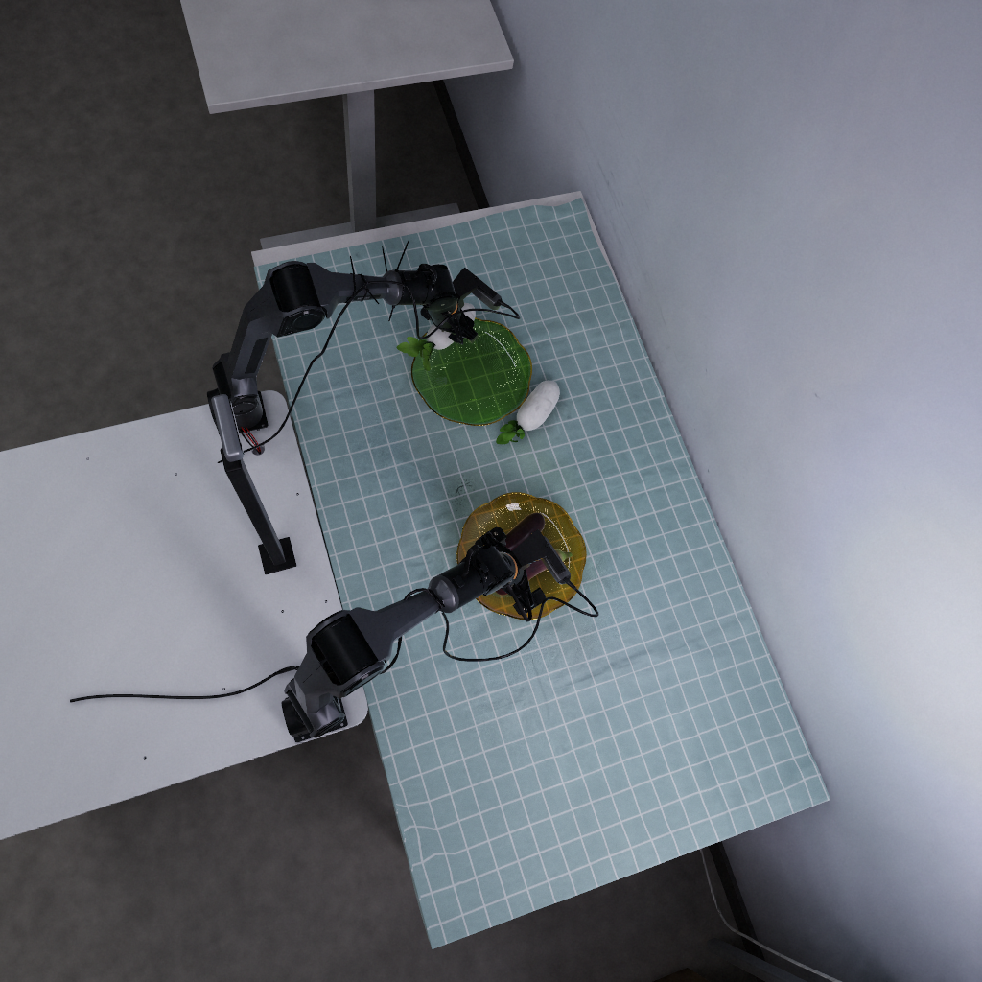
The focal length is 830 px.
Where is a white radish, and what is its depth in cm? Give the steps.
Location: (540, 398)
Edges: (506, 443), (557, 384)
Apparent span = √((557 − 506)² + (443 − 384)²) = 78 px
Real span ≈ 16.3 cm
Depth = focal length × real span / apparent span = 830 × 16.3 / 78 = 173.4 cm
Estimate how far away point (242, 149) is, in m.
2.74
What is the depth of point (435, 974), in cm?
202.1
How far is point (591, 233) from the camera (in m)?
1.88
